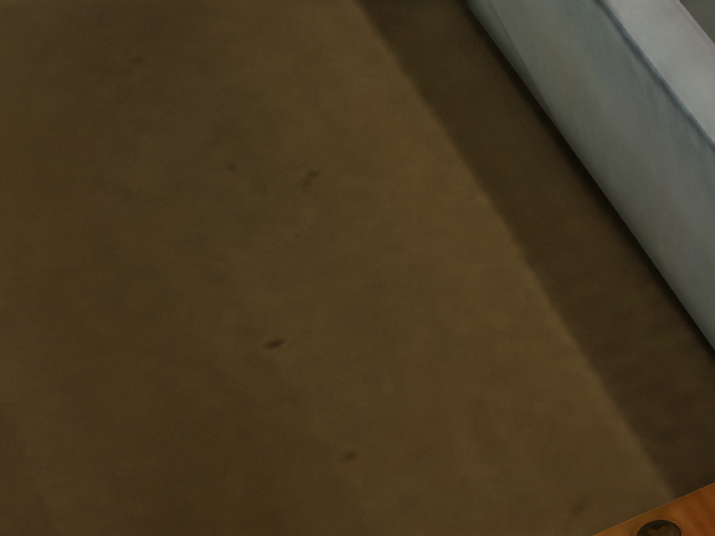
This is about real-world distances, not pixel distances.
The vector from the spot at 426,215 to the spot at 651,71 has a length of 9.9 cm.
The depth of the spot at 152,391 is 61.3 cm.
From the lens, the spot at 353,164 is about 63.8 cm away.
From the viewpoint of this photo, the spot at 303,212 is 63.3 cm away.
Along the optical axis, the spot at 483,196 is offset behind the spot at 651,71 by 8.6 cm.
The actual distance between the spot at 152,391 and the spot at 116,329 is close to 2.2 cm.
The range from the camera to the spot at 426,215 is 62.0 cm.
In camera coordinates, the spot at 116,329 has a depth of 62.9 cm.
